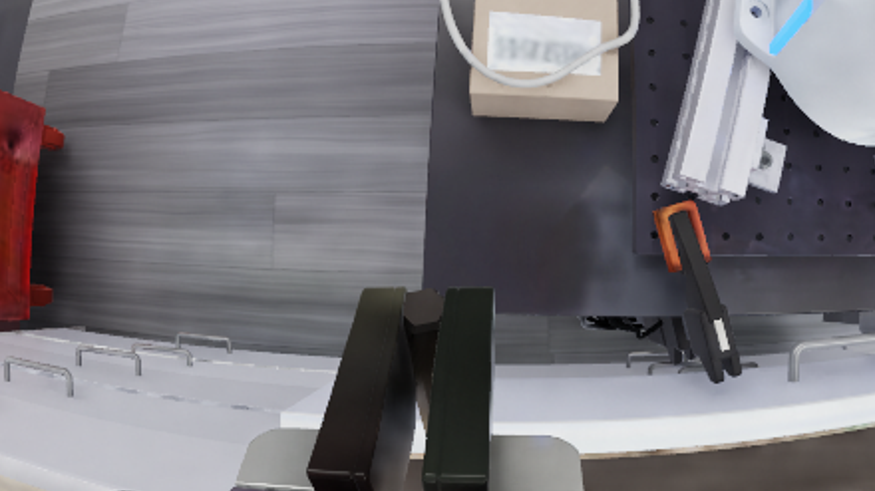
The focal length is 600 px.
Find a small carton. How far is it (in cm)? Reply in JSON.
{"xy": [502, 46], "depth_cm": 36.0}
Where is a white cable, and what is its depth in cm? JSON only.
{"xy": [444, 6], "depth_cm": 36.0}
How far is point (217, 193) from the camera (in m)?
1.124
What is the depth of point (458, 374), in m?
0.074
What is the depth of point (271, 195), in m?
1.124
